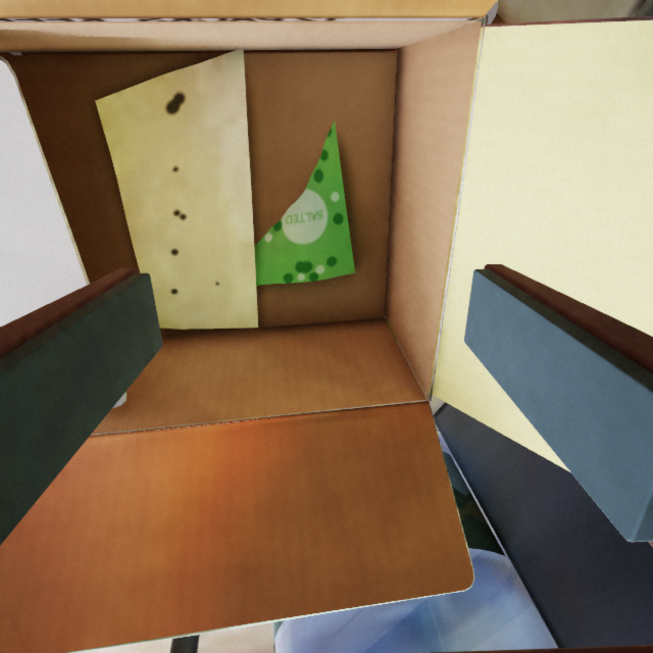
**Estimate the distance between the camera and the cream speckled scrap near (x=212, y=275). Measure in mm.**
Roughly 305 mm.

**Is it the point at (x=572, y=624) or the point at (x=580, y=76) that's closer to the camera?**
That would be the point at (x=580, y=76).

**Identify the one closer to the camera: the point at (x=227, y=87) or the point at (x=311, y=359).**
Closer: the point at (x=227, y=87)

**Q: distance between the cream speckled scrap near (x=212, y=275) and the green snack bag near (x=303, y=257)? Measure in mm.**
approx 71 mm

**Which is closer to the camera if you compare the point at (x=329, y=361) and the point at (x=428, y=342)?**
Pretty sure it's the point at (x=428, y=342).

**I'd like the distance from the camera to the green snack bag near (x=303, y=257). Measure in mm.**
I'd estimate 306 mm.

**Along the viewing direction, how far away is the point at (x=169, y=385)? Measure in mm.**
It's about 282 mm away.

